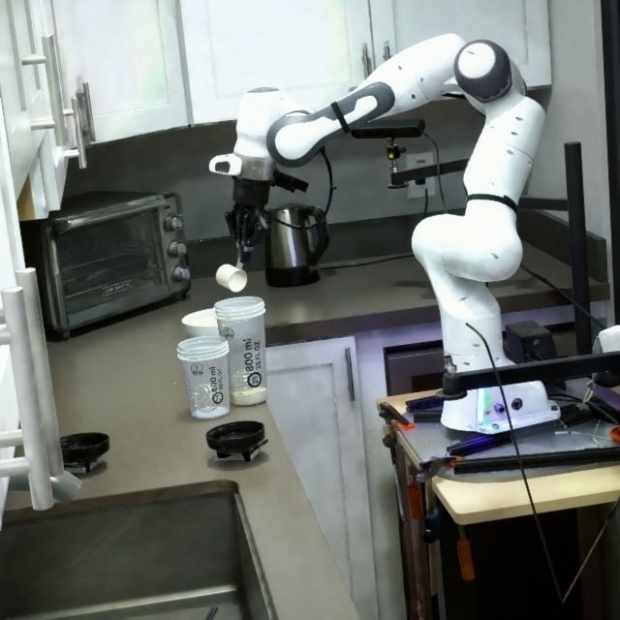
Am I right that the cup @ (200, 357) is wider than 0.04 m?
Yes
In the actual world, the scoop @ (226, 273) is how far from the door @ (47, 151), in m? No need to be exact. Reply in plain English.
0.8 m or so.
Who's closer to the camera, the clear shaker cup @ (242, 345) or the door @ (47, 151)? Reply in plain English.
The door sits closer.
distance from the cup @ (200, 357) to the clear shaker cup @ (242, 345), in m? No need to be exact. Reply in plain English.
~0.1 m
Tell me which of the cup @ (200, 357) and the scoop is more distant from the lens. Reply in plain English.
That's the scoop.
